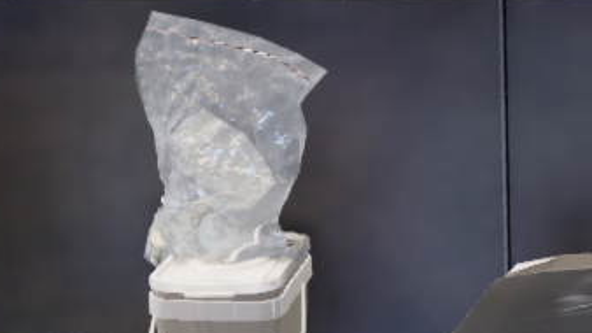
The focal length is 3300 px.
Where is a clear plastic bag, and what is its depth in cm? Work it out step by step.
Location: (198, 69)
Opposite edges: (201, 259), (236, 29)
Apparent size = √((236 − 201)² + (259 − 29)²) = 233 px
Actual size ≈ 31.9 cm
Distance = focal length × actual size ÷ apparent size = 3300 × 31.9 ÷ 233 = 451.8 cm
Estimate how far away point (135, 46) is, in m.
4.663
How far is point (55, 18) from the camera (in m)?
4.690
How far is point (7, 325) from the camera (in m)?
4.864
